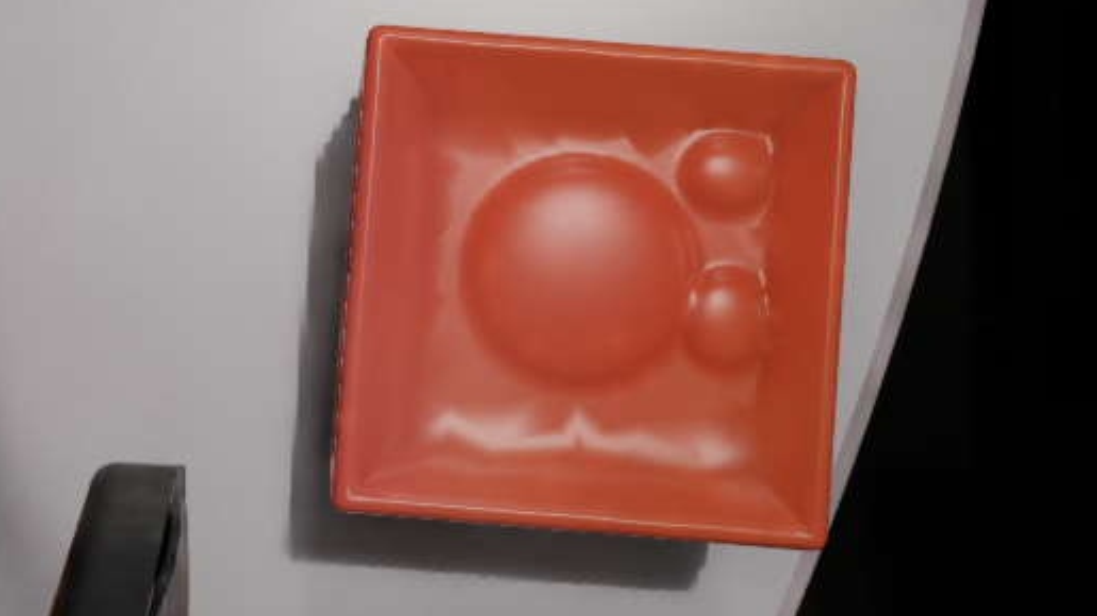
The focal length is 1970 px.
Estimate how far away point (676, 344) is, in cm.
21.6
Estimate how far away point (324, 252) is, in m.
0.27
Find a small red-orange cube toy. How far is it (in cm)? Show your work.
Position in the image: (633, 280)
Edge pixels: (345, 268), (841, 306)
Span in pixels = sqrt((841 - 345)^2 + (306 - 268)^2) = 497 px
Actual span ≈ 5.3 cm
Distance from the camera = focal length * actual span / span in pixels = 1970 * 5.3 / 497 = 21.0 cm
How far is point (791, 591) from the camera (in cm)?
26.3
